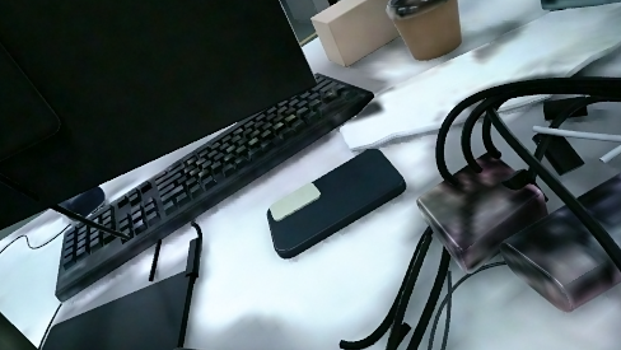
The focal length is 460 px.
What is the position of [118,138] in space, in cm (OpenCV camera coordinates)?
(-13.0, -2.5, 29.9)

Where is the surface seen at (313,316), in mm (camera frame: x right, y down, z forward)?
(1, 100, 335)

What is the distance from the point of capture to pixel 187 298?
0.393 meters

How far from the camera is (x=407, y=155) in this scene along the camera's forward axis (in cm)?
44.5

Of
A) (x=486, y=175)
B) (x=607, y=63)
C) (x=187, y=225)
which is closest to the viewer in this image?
(x=486, y=175)

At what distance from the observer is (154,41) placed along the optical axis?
26.8 centimetres

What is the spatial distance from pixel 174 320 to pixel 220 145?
0.864 ft

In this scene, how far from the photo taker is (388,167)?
16.74 inches

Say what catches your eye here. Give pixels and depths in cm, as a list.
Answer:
- phone (377, 180): 41.7 cm
- white crumpled sheet (391, 108): 50.7 cm
- takeaway coffee cup (435, 19): 54.9 cm

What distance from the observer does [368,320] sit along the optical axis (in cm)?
31.5

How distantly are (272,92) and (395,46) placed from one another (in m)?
0.417

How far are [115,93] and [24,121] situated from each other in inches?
2.29

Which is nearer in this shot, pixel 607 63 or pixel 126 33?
pixel 126 33

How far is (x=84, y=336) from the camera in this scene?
1.328 ft

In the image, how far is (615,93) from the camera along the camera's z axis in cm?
32.4

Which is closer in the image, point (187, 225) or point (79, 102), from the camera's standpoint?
point (79, 102)

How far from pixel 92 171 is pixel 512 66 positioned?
1.283ft

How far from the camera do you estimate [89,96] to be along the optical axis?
282 mm
